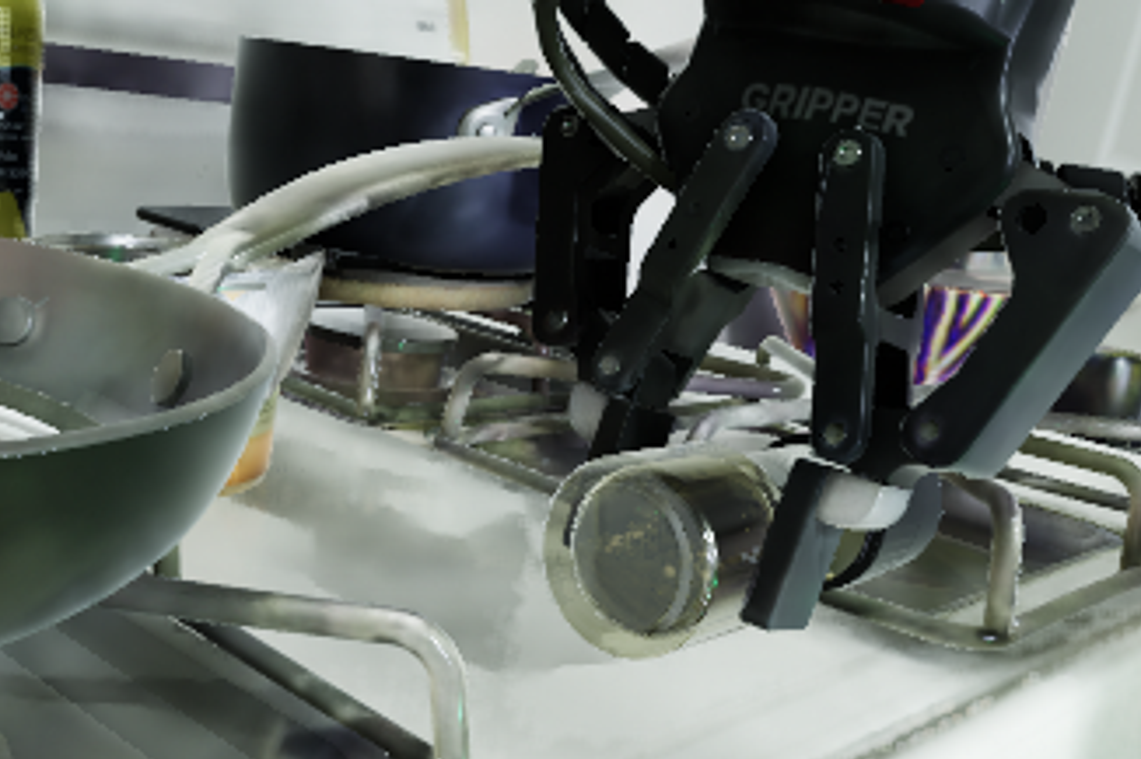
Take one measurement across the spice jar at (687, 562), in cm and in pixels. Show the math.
Real span ≈ 4.5 cm
Opposite edges: (687, 440), (687, 647)
Span in pixels = 647 - 440 = 207 px
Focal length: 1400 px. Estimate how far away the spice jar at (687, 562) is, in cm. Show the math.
Depth = focal length * real span / span in pixels = 1400 * 4.5 / 207 = 30.4 cm
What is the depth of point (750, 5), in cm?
29.1
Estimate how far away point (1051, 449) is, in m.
0.45
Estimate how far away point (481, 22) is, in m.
1.22
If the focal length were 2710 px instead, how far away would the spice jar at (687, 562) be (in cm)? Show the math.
Depth = focal length * real span / span in pixels = 2710 * 4.5 / 207 = 58.9 cm
